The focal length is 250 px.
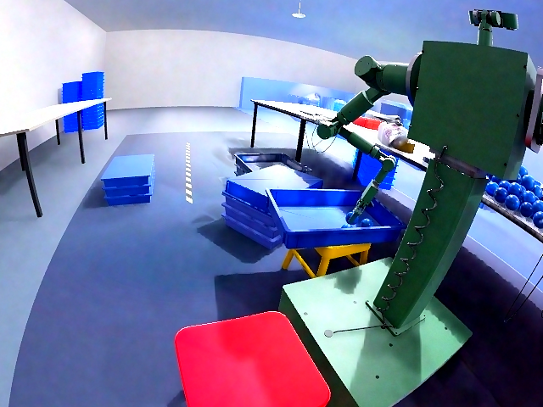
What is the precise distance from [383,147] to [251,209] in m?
0.87

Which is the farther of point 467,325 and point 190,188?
point 190,188

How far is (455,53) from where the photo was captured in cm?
41.6

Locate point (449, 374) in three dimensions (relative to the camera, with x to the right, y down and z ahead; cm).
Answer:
(82.0, 78.9, 76.7)

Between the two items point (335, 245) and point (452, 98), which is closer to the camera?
point (452, 98)

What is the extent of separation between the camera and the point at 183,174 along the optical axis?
2.57m

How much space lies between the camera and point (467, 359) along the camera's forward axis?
82.1 cm

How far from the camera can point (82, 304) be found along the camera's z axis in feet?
3.03

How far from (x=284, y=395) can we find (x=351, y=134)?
0.98 m

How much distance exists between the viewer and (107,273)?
3.784 ft

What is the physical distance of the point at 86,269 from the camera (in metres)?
1.14

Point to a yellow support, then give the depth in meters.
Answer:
(344,252), 1.090 meters

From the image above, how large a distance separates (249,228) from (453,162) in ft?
4.24

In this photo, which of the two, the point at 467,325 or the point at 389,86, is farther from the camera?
the point at 467,325

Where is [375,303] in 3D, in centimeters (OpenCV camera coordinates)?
(36.3, 35.2, 78.3)

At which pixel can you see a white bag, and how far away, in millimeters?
(392, 136), 1222 millimeters

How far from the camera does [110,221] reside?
1597 mm

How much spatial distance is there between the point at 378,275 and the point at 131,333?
1086 millimetres

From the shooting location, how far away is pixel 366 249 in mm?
1151
